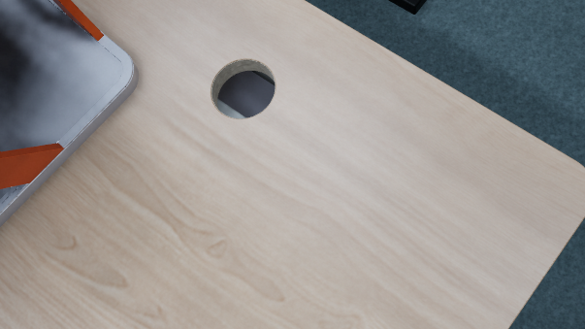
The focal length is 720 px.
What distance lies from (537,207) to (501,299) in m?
0.067

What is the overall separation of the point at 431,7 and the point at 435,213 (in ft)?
2.620

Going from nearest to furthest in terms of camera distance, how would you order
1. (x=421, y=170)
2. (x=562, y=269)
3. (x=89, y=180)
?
(x=421, y=170)
(x=89, y=180)
(x=562, y=269)

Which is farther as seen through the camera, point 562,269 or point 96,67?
point 562,269

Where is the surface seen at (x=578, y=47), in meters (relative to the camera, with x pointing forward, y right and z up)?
(1.152, 0.455, 0.187)

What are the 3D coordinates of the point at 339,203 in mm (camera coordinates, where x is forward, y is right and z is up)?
(501, 32, -27)

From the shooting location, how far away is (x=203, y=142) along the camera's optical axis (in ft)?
1.747

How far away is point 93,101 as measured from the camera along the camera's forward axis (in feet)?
1.785

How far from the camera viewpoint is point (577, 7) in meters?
1.176

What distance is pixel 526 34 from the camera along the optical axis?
1173 mm

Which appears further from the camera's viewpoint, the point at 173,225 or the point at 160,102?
the point at 160,102

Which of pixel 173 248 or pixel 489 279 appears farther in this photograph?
pixel 173 248

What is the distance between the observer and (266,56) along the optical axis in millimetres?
549

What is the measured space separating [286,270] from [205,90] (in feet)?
0.502

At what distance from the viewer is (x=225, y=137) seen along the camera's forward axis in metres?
0.531

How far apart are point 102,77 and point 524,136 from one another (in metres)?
0.313

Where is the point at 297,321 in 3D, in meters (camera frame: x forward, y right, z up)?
(0.477, 0.003, -0.104)

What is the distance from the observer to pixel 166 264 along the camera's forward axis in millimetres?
504

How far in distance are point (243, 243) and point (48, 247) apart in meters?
0.145

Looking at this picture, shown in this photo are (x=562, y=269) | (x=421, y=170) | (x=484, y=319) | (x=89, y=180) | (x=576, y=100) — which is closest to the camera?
(x=484, y=319)

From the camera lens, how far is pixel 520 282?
46.4 cm

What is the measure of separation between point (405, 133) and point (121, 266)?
22.1 cm

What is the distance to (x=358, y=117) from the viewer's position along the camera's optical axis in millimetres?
520
